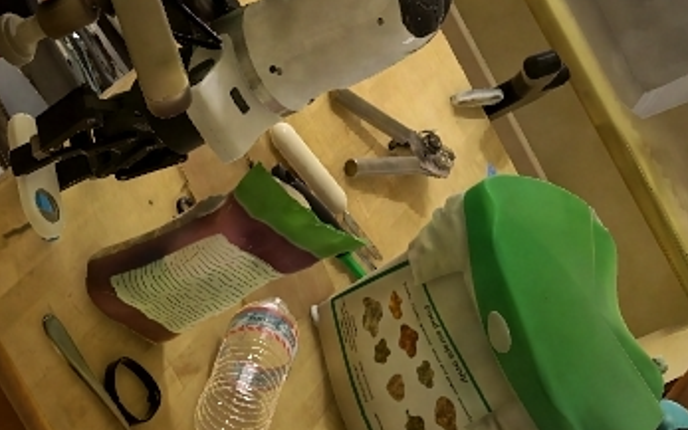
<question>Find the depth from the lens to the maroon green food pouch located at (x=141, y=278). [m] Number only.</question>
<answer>2.28</answer>
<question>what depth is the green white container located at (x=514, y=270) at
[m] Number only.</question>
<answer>2.48</answer>
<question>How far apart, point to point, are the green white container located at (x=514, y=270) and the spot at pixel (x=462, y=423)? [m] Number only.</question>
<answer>0.14</answer>
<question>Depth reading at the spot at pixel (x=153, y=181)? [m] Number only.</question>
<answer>2.46</answer>
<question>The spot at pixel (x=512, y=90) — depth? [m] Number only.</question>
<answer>3.13</answer>
